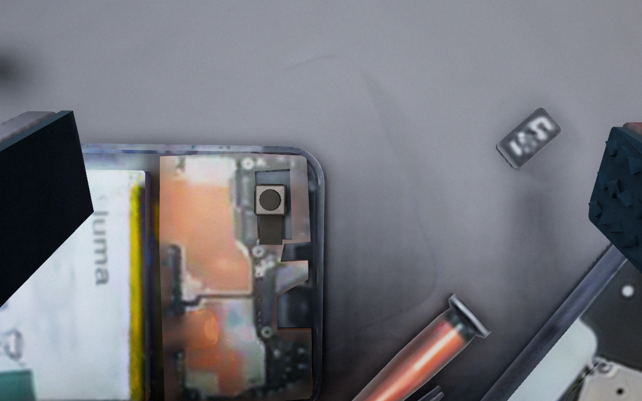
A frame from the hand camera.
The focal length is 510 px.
For this image, determine the depth of the copper screwdriver at column 420, row 349. Answer in a sentence.
The distance from the camera to the copper screwdriver at column 420, row 349 comes out to 0.133 meters.
Estimate depth: the spot at pixel column 97, row 280. Answer in a sentence.
The camera sees the spot at pixel column 97, row 280 at a depth of 0.135 meters.
Distance of the spot at pixel column 78, row 252 relative to the spot at pixel column 272, row 338? Answer in a sentence.
A straight line from the spot at pixel column 272, row 338 to the spot at pixel column 78, row 252 would be 0.056 meters long.
Please tell me the depth of the spot at pixel column 280, row 182 as seen from the camera. Answer in a sentence.
The spot at pixel column 280, row 182 is at a depth of 0.138 meters.
Not the pixel distance, the real one: how far is the copper screwdriver at column 420, row 349 from the spot at pixel column 66, row 395? Answer in a sentence.
A string stretched from the copper screwdriver at column 420, row 349 to the spot at pixel column 66, row 395 would measure 0.095 meters.
How far off is the spot at pixel column 66, row 395 from whoever took this picture? Answer in a sentence.
From where the picture was taken, the spot at pixel column 66, row 395 is about 0.137 meters away.
How far into the scene is the spot at pixel column 70, row 258, counting from the camera? Answer in a sentence.
Relative to the camera, the spot at pixel column 70, row 258 sits at a depth of 0.135 meters.
